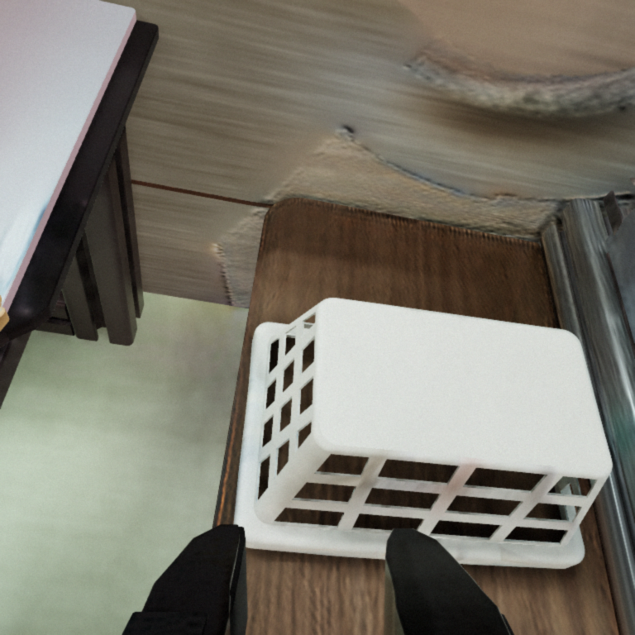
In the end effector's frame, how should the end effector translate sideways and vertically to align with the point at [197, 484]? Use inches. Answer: Left: 3.0 in, down: 3.0 in
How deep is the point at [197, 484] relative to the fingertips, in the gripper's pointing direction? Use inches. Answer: Around 8.4 in
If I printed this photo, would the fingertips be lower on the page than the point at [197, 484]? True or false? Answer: True
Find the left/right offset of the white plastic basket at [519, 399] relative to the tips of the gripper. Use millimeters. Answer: Right: 74 mm
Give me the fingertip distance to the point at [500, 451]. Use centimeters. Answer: Around 8.6 cm
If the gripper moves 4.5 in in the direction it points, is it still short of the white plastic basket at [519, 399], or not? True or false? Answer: False
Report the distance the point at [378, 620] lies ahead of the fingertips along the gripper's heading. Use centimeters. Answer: Around 7.2 cm
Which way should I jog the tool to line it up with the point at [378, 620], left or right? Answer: Right
